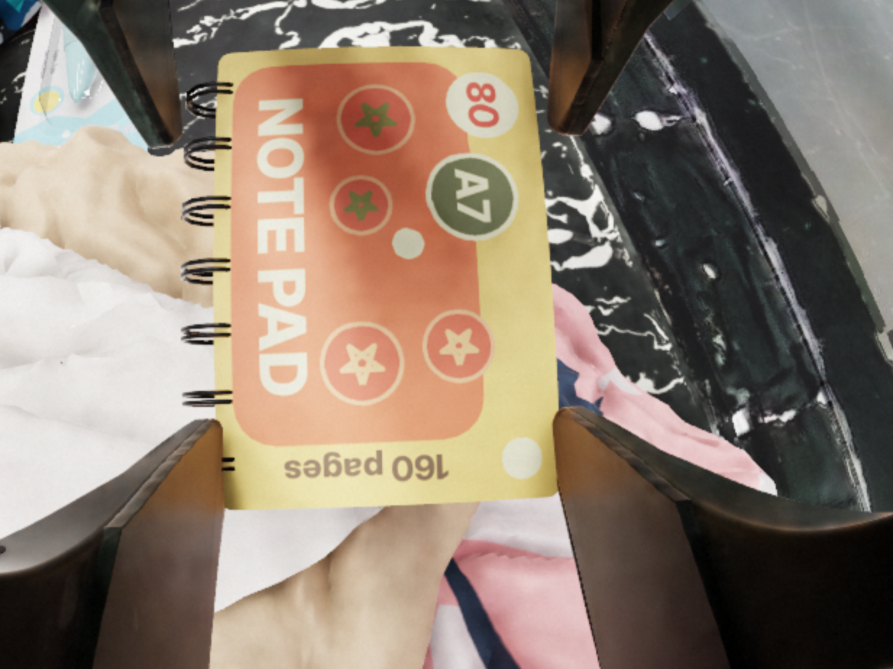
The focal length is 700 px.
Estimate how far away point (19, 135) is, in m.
0.309
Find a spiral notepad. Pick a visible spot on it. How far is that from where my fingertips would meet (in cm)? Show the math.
Where the fingertips would meet: at (388, 406), depth ≈ 14.7 cm
Spiral notepad: at (424, 355), depth ≈ 15.1 cm
Ahead = object depth − fingertip depth = 15.1 − 14.7 = 0.4 cm
Right of the fingertips ≈ 0.8 cm
Down from the fingertips ≈ -1.1 cm
Total distance = √(ahead² + right² + down²) = √(0.4² + 0.8² + (-1.1)²) = 1.4 cm
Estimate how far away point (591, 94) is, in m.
0.135
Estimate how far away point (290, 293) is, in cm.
15.0
